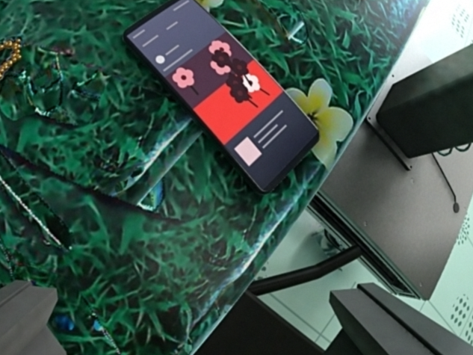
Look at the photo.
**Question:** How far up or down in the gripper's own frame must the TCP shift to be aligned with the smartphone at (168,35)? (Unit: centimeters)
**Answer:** 14 centimeters up

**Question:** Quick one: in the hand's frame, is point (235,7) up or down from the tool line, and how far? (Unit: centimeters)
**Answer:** 18 centimeters up

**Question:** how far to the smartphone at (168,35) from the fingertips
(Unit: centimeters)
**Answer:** 22 centimeters

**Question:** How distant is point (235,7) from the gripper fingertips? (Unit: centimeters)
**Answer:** 27 centimeters

